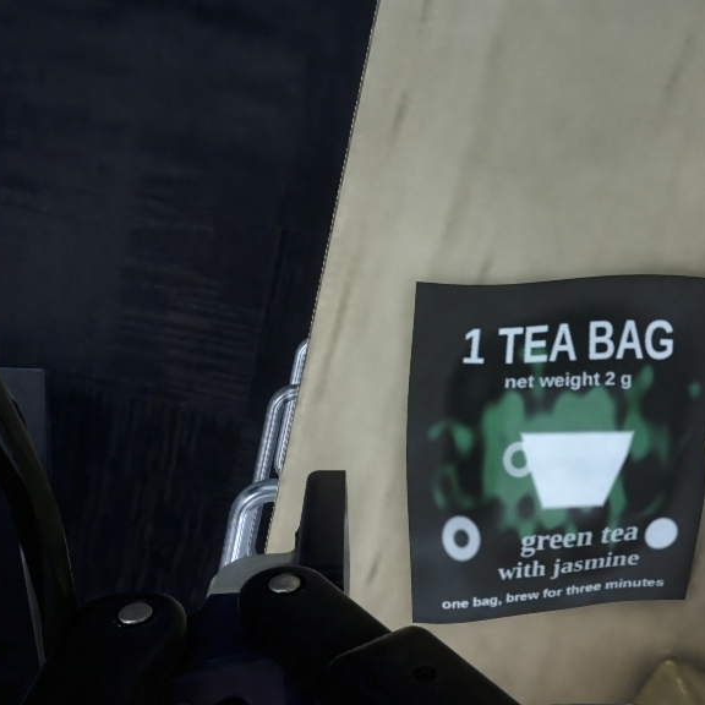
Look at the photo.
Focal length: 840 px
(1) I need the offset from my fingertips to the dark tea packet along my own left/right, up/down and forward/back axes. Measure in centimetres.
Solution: Right: 0.8 centimeters, up: 0.2 centimeters and forward: 0.9 centimeters.
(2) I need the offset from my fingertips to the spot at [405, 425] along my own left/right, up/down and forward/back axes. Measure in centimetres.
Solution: Left: 2.8 centimeters, up: 0.9 centimeters and forward: 1.4 centimeters.
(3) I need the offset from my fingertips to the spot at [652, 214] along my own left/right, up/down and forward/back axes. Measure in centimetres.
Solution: Right: 2.2 centimeters, up: 5.3 centimeters and forward: 1.8 centimeters.
